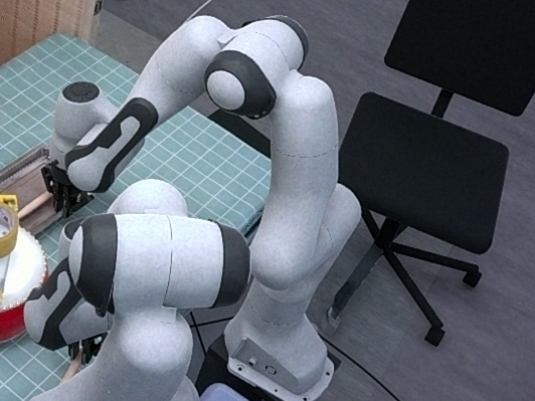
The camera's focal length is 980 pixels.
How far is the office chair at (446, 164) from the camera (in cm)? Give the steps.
Real size ≈ 47.3 cm
Opposite edges: (348, 127), (503, 186)
Apparent size = sqrt((503 - 348)^2 + (186 - 127)^2) = 166 px
Depth = focal length * real size / apparent size = 980 * 47.3 / 166 = 279.2 cm
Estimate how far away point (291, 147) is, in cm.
155.0
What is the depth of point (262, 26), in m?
1.573
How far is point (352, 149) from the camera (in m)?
2.807
